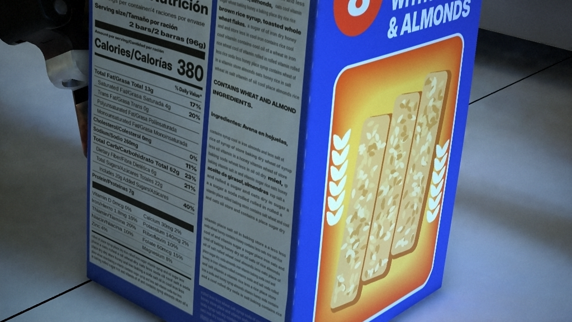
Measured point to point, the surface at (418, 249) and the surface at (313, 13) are 115 mm apart.
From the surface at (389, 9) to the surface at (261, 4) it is 39 mm.
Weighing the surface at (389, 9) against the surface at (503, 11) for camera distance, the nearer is the surface at (389, 9).
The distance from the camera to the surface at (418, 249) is 369 mm.
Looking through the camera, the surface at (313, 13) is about 285 mm away.
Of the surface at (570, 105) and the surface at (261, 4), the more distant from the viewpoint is the surface at (570, 105).
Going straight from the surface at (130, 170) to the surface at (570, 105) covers 324 mm.
